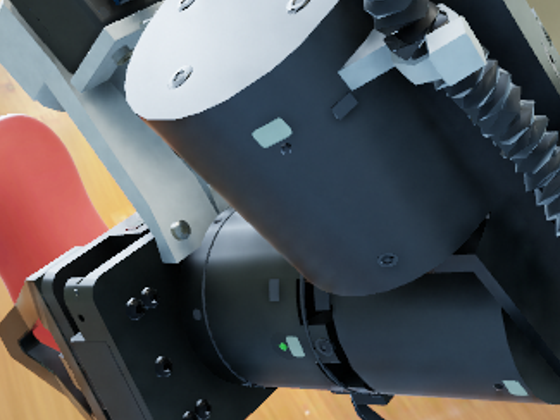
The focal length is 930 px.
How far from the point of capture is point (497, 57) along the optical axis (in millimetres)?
166

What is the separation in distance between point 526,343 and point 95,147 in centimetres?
13.3

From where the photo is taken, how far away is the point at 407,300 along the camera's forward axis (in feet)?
0.697

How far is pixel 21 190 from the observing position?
0.323 metres

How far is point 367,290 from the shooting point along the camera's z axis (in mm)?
193

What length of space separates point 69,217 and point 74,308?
0.294 feet

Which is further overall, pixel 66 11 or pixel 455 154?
pixel 66 11

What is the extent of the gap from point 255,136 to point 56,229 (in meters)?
0.185

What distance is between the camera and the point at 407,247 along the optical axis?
0.183 meters

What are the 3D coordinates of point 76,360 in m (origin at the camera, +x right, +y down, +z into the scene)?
(-0.059, 0.044, 0.270)

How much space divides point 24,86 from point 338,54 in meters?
0.148

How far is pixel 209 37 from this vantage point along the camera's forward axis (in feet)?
0.579

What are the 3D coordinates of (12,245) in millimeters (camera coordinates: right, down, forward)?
(-91, 12, 321)

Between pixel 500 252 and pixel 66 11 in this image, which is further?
pixel 66 11

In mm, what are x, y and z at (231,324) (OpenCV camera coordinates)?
(-13, 31, 253)

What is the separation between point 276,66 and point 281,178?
0.93 inches

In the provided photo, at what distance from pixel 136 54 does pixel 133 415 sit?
0.113m

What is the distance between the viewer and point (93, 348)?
25.5 cm

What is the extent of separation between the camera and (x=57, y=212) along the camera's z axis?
332 millimetres

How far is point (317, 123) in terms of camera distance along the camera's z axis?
0.532 ft
